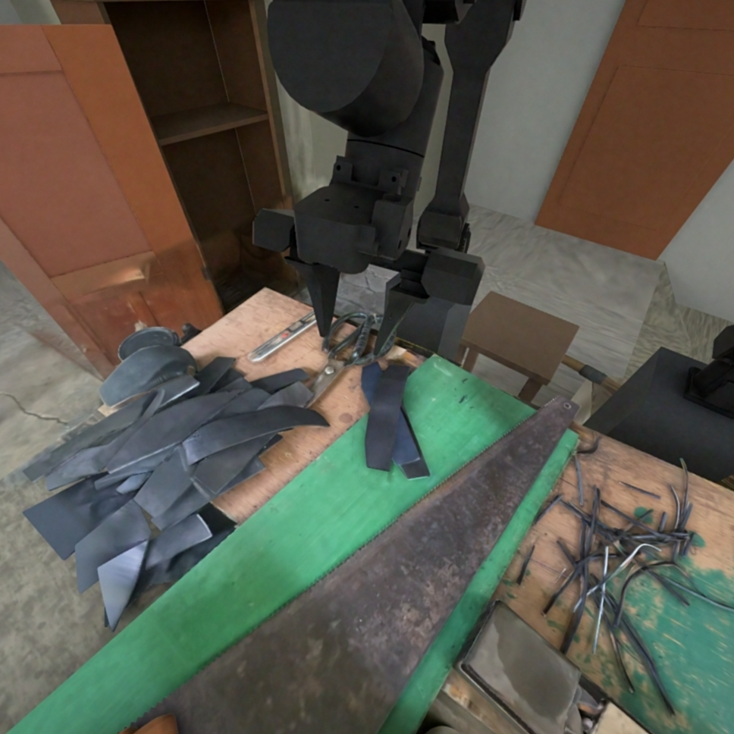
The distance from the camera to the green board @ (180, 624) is 285 millimeters.
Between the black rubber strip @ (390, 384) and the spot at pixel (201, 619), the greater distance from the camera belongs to the black rubber strip @ (390, 384).
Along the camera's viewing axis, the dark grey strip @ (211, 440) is 348 millimeters out.
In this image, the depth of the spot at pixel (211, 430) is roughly 355 millimeters.
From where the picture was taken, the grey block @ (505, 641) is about 262 millimeters away.
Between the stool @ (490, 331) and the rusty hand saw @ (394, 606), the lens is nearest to the rusty hand saw.
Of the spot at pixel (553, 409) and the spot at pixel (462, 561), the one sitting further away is the spot at pixel (553, 409).
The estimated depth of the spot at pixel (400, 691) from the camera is 257 millimeters.
